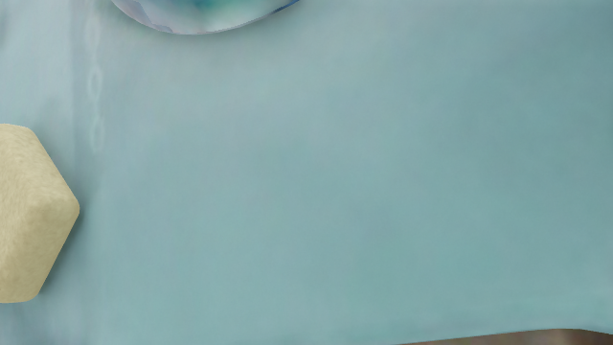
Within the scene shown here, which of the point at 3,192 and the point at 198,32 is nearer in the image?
the point at 198,32

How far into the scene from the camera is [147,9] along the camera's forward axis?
0.22 metres

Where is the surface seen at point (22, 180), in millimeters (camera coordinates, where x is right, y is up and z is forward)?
(-133, -4, 243)

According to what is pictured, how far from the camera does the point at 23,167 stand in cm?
24.9

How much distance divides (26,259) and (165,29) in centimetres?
12.5

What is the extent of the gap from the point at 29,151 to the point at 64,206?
0.137 ft

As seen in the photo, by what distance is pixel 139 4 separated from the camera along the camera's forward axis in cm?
22.1

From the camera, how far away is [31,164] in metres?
0.25

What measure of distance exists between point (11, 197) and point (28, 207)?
0.058ft

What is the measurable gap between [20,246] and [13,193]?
0.03 metres

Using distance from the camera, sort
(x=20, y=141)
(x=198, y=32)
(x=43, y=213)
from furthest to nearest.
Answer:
(x=20, y=141) > (x=43, y=213) > (x=198, y=32)

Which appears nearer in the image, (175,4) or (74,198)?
(175,4)

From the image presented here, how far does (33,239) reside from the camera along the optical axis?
9.40 inches

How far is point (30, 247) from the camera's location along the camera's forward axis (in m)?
0.24

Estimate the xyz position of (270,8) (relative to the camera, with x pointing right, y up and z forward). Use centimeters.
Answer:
(-1.3, 6.0, 18.9)

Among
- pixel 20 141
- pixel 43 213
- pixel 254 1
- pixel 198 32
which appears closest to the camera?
pixel 254 1

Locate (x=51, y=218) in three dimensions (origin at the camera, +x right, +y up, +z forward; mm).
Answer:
(-116, -21, 237)

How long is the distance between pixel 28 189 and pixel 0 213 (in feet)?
0.08

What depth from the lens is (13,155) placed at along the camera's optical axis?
254 millimetres

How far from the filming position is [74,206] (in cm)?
24.5

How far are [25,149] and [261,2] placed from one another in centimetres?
15.2

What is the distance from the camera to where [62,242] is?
0.25 m

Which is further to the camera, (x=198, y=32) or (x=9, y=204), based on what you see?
(x=9, y=204)
